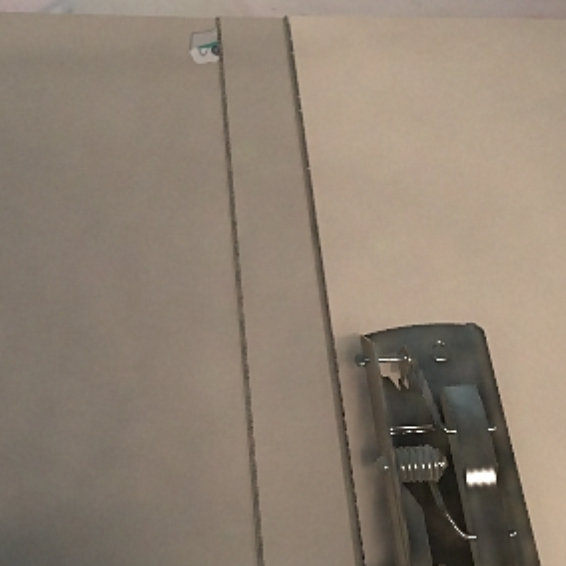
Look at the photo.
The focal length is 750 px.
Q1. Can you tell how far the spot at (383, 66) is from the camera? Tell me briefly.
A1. 21.9 cm.

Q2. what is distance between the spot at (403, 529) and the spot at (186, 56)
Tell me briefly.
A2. About 14.2 cm.

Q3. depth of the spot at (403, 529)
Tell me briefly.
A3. About 14.2 cm from the camera.

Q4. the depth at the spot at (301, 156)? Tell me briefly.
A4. Maybe 20.0 cm.

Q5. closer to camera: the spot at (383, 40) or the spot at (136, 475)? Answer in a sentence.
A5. The nearer one is the spot at (136, 475).

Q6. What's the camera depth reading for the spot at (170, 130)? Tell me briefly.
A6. Roughly 20.1 cm.

